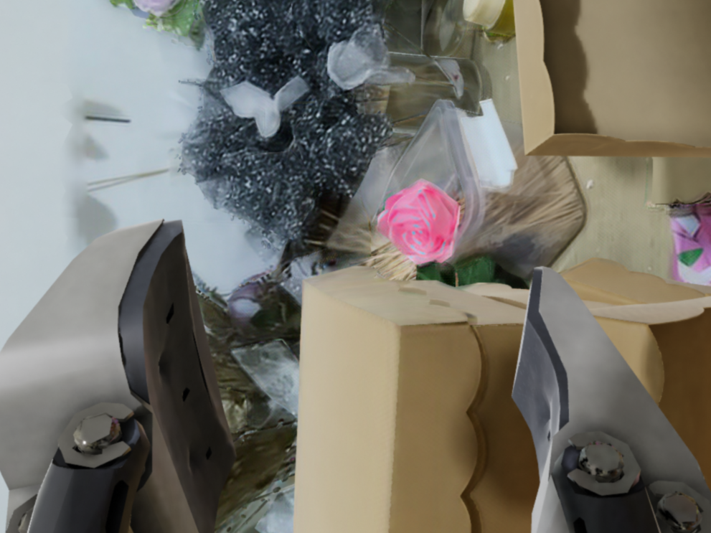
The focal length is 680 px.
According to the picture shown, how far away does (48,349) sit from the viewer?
84 mm

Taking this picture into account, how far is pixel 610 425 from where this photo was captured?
3.68 inches

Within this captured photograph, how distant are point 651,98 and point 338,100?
1.185 ft

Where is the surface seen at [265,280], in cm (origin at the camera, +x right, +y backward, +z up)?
(-9.1, -69.5, -1.4)

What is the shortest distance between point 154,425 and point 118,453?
0.44 inches

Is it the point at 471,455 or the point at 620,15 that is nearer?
the point at 471,455

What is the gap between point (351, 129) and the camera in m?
0.601

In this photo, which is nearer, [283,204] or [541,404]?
[541,404]

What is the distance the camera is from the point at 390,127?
24.44 inches

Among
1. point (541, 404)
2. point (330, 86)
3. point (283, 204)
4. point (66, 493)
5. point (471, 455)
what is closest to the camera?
point (66, 493)

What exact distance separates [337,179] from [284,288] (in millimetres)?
137

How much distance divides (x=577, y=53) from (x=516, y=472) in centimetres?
17.3

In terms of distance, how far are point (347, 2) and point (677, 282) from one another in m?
0.371

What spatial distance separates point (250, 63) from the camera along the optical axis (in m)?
0.646

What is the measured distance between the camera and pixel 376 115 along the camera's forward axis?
61.7 centimetres

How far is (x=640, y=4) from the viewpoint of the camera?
0.295m

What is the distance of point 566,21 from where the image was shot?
28.8cm

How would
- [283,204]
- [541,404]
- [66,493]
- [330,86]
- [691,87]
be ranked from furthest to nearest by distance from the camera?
1. [330,86]
2. [283,204]
3. [691,87]
4. [541,404]
5. [66,493]

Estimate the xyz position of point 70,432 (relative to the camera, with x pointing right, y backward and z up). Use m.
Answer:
(-0.033, -0.078, -0.019)

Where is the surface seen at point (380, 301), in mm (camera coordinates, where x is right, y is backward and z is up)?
(9, -251, -13)

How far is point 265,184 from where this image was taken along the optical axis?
1.990ft

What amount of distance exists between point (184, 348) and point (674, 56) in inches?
10.56

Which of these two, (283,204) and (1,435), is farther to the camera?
(283,204)
